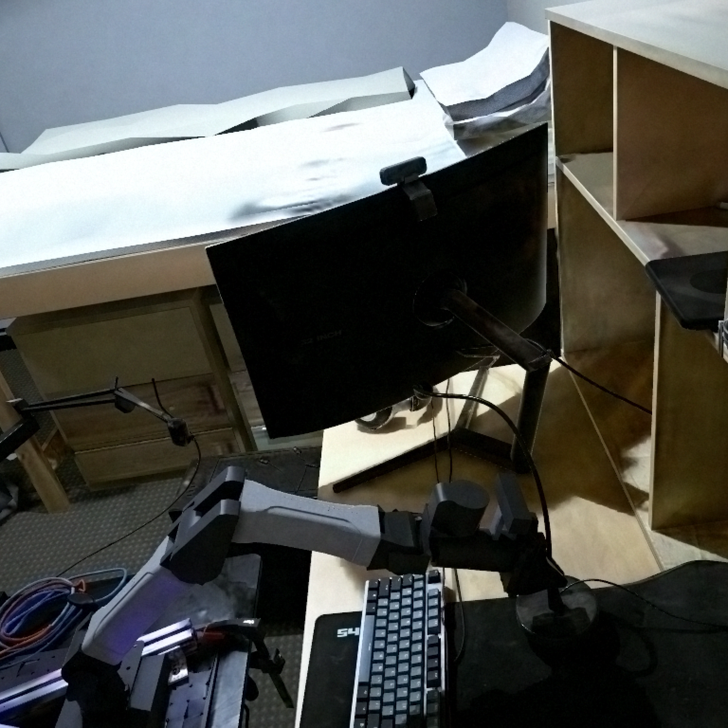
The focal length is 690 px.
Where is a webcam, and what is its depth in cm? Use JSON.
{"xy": [424, 209], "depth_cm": 120.4}
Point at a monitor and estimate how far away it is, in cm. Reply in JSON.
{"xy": [370, 318], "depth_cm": 123.7}
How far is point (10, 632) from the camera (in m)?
1.20
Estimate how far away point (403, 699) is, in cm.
94.4
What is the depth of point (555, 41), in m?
1.31
